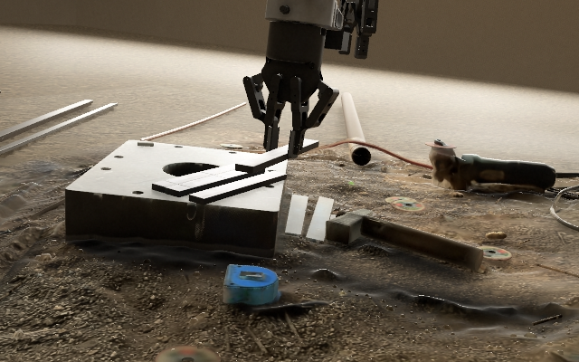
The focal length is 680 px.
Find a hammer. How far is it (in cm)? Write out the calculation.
Pixel: (452, 249)
Edge pixels: (326, 220), (483, 252)
Span in pixels = sqrt((483 - 326)^2 + (252 - 220)^2) = 160 px
True span ≈ 22.2 cm
Distance = focal length * true span / span in pixels = 680 * 22.2 / 160 = 94.3 cm
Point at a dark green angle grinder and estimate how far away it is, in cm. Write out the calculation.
Pixel: (479, 177)
Edge pixels: (429, 160), (549, 188)
Span in pixels = sqrt((549 - 429)^2 + (188 - 160)^2) = 123 px
True span ≈ 24.3 cm
Distance = focal length * true span / span in pixels = 680 * 24.3 / 123 = 134.3 cm
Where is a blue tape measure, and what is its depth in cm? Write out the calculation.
Pixel: (247, 287)
Edge pixels: (223, 283), (278, 286)
Span in pixels = sqrt((278 - 223)^2 + (286 - 283)^2) = 55 px
True span ≈ 6.4 cm
Distance = focal length * true span / span in pixels = 680 * 6.4 / 55 = 79.1 cm
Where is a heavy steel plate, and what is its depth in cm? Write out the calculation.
Pixel: (106, 210)
Edge pixels: (66, 187), (282, 206)
Span in pixels = sqrt((282 - 66)^2 + (206 - 187)^2) = 217 px
True span ≈ 28.7 cm
Distance = focal length * true span / span in pixels = 680 * 28.7 / 217 = 89.9 cm
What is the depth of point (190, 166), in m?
1.108
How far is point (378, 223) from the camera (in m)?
0.997
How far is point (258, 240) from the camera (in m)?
0.900
